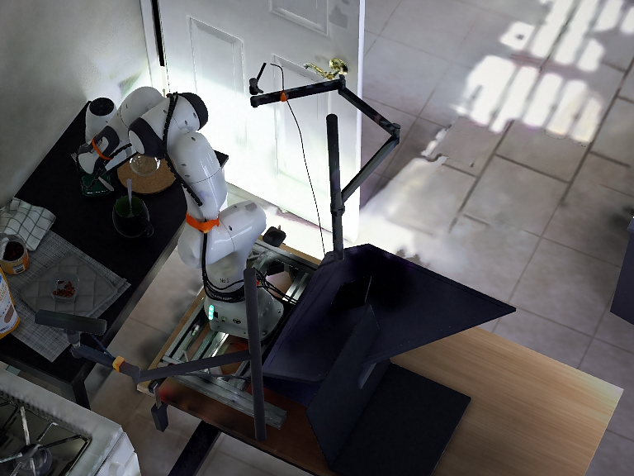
> Say the depth of the orange open can at [5, 265].
445 cm.
> Taking depth into account, what's the distance between the orange open can at [5, 265] and the black folded panel at [345, 415]?
109 cm.
> Tell me how far into the scene the dark mug at [119, 214] sits, measured from the camera.
457 cm.
> What distance is the white checked towel at [34, 221] from the camera at?
456 cm.
> Is the spot at pixel [370, 168] less than 200 cm from the camera? Return a boolean.
False
